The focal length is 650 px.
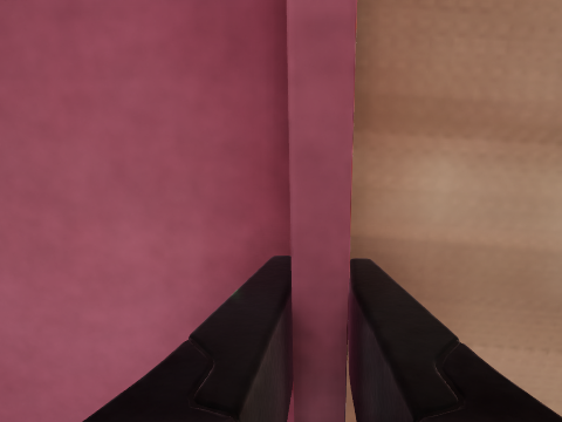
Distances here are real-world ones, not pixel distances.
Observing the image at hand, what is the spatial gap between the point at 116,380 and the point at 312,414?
6.2cm

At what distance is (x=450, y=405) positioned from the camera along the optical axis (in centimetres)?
6.7

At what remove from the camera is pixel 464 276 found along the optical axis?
0.136 m

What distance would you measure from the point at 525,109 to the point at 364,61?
3.1 centimetres

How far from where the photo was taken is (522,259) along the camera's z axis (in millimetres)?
133

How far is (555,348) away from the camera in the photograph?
0.142m

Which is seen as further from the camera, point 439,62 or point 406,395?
point 439,62

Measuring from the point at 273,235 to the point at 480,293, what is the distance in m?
0.047

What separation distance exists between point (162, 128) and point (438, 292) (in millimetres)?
67

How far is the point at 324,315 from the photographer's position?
3.63 inches

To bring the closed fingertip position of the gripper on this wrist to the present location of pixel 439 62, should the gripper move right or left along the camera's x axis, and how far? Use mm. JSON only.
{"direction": "right", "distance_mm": 21}

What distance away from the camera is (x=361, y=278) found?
10.3 cm

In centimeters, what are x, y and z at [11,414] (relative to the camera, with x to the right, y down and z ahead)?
(-6.2, 4.7, 15.4)

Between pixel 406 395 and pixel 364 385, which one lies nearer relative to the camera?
pixel 406 395

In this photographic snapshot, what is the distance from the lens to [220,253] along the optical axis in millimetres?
130

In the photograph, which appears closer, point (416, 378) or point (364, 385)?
point (416, 378)

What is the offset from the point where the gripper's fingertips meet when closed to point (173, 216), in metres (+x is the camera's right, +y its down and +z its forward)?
(-0.028, -0.012, 0.009)

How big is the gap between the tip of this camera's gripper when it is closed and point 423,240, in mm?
28

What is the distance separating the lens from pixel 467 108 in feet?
0.394

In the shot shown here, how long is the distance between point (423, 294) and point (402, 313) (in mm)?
51

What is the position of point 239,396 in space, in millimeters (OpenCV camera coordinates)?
(-4, 20, 69)

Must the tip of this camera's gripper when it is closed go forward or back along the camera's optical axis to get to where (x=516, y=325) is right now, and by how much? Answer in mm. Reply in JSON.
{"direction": "forward", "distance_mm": 22}

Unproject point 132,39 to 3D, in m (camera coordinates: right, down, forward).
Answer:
(-0.025, -0.029, 0.112)

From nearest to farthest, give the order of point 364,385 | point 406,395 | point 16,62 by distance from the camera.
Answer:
point 406,395, point 364,385, point 16,62

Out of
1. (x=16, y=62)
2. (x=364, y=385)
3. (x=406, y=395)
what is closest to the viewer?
(x=406, y=395)

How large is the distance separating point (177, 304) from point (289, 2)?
79mm

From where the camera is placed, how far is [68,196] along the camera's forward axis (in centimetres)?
12.7
